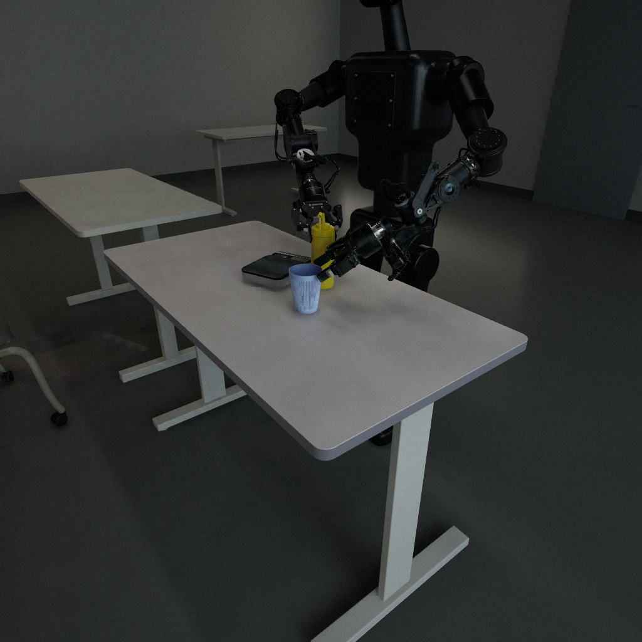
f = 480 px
[INFO] closer: the chair located at (59, 419) or the blue cup located at (305, 292): blue cup
[INFO] the point at (299, 116) camera depth (m): 1.44
[INFO] nearest pick (the point at (279, 427), the point at (303, 492)): point at (303, 492)
